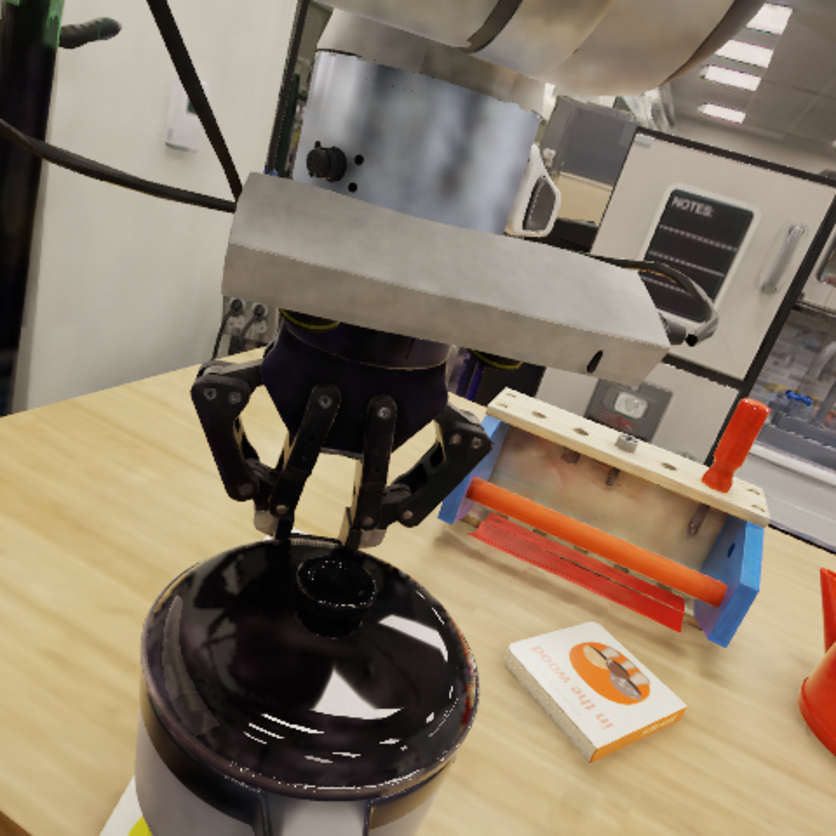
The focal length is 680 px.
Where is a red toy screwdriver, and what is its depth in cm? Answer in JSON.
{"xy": [735, 455], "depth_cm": 55.9}
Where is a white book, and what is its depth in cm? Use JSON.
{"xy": [577, 688], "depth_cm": 45.9}
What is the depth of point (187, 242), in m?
1.321
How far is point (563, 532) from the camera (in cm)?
55.8
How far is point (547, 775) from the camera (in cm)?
40.4
